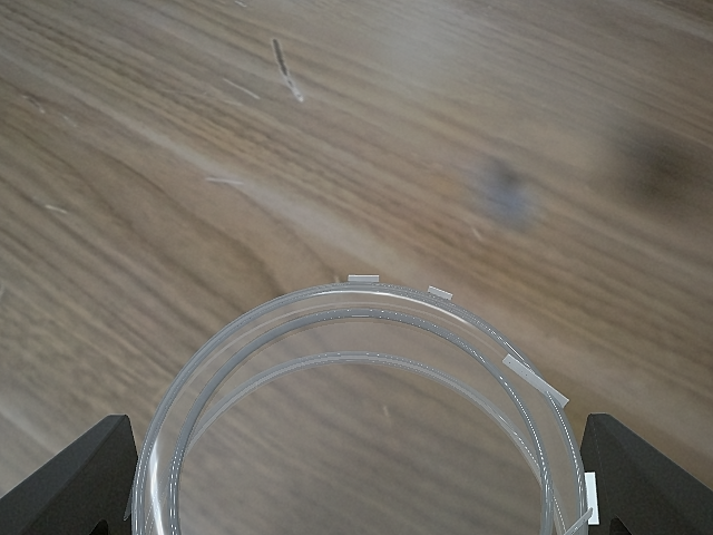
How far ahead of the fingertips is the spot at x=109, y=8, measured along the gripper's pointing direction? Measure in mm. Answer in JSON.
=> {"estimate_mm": 247}
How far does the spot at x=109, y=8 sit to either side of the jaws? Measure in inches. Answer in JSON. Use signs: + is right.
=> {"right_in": -4.2}
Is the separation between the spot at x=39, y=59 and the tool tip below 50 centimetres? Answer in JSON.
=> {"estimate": true}
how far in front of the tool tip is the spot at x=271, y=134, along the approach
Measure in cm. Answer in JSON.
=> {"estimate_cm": 18.1}
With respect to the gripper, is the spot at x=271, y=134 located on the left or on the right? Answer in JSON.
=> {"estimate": "left"}
